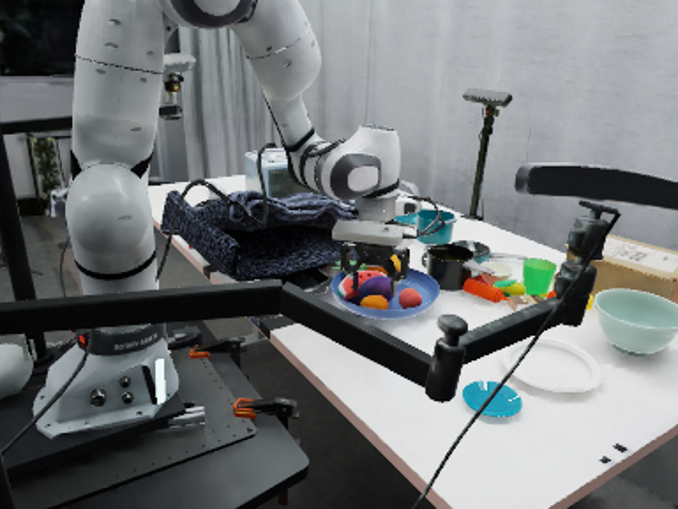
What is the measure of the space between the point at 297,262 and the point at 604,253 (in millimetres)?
718

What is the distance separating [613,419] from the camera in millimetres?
888

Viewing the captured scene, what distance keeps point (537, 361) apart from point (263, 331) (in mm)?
553

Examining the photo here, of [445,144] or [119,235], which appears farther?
[445,144]

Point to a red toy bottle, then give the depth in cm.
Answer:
(482, 292), 126.4 cm

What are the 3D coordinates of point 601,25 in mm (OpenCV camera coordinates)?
(758, -661, 1570)

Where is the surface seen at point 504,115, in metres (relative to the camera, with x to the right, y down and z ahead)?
(0.575, -0.483, 1.898)

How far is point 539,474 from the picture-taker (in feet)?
2.544

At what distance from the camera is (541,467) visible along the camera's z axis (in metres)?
0.788

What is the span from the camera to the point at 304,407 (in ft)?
6.930

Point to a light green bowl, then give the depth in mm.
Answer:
(654, 324), 1108 mm

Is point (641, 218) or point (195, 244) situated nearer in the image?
point (195, 244)

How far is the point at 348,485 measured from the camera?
175.5 cm

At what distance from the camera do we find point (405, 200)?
3.535 feet

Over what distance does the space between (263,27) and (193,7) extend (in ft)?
0.435

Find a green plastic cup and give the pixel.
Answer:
(542,278)

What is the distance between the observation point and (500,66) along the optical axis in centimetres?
187.9

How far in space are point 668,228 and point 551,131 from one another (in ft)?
1.608

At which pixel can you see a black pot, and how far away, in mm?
[451,276], 1292 mm

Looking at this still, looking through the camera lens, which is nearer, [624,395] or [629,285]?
[624,395]

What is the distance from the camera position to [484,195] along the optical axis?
6.710 ft
